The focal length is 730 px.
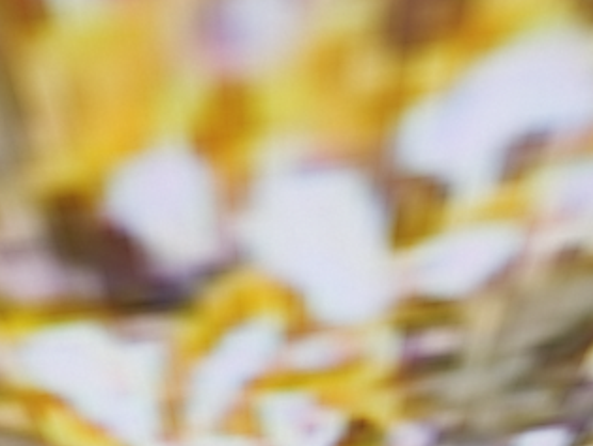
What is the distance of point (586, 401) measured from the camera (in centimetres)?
8.0

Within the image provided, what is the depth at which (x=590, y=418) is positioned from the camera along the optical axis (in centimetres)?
8.2

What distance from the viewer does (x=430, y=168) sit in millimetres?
57

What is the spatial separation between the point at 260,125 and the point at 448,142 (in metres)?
0.014

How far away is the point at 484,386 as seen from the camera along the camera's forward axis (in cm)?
7.6

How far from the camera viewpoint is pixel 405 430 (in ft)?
0.259

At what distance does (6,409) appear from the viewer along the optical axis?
2.64 inches

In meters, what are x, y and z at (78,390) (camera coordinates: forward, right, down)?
(0.067, -0.021, 0.016)

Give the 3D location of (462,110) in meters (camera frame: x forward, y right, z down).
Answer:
(0.054, 0.011, -0.008)

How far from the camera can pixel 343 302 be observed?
65 mm

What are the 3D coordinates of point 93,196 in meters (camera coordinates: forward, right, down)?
(0.053, -0.015, -0.002)

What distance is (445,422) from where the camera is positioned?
79mm

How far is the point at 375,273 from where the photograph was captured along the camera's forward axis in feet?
0.207
